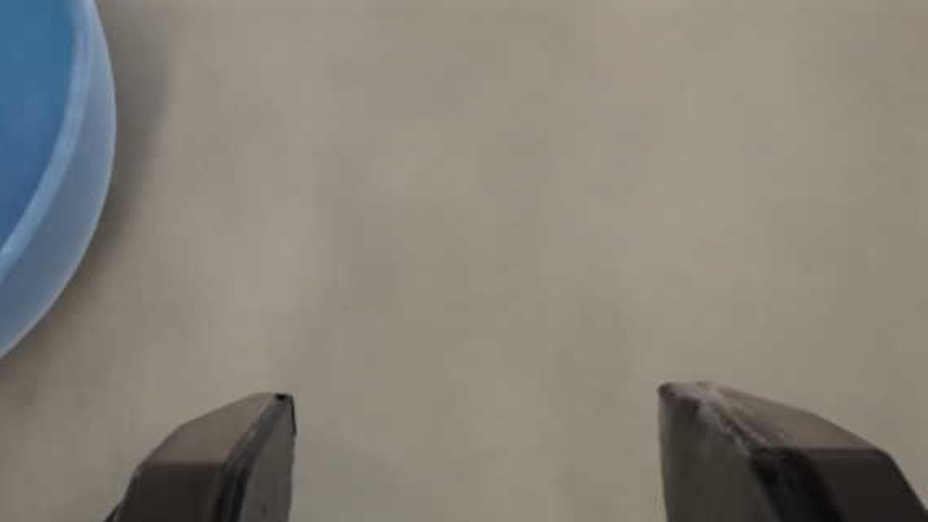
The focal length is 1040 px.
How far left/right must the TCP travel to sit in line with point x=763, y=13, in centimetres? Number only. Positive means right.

7.4

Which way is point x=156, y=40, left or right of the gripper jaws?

left

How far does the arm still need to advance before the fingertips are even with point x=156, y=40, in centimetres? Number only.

16.8

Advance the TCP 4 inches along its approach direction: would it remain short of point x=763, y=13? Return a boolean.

True

